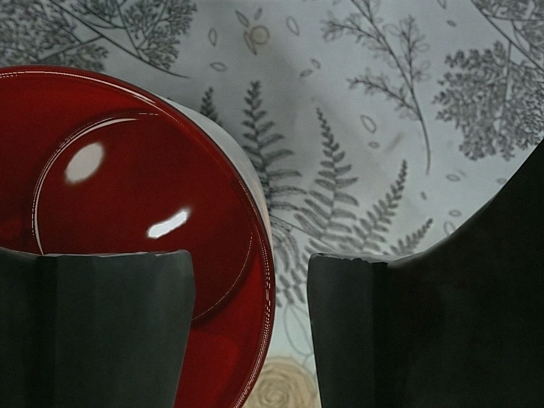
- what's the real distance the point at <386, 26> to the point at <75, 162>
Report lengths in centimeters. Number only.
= 14.0
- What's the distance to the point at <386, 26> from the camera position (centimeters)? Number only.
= 23.0
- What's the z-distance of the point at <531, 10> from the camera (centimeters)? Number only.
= 23.0
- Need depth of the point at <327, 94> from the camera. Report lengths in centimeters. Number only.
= 23.2
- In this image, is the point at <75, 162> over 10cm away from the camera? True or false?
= true
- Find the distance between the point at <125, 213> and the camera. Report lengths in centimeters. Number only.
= 22.3
